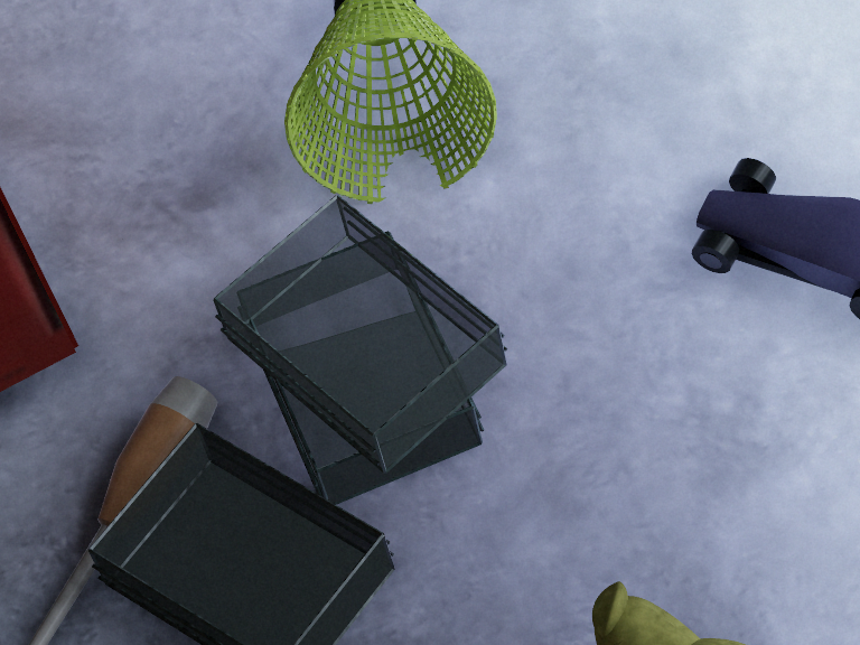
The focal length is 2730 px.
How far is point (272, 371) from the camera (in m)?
0.72
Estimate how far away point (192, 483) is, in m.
0.73
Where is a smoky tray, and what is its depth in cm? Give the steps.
Position in the image: (233, 548)
Endpoints: (137, 491), (351, 625)
Apparent span = sqrt((351 - 137)**2 + (625 - 491)**2) = 252 px
Physical span ~ 6.7 cm
Distance from the camera = focal length * physical span / apparent span = 2730 * 6.7 / 252 = 72.6 cm
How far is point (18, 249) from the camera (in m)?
0.70
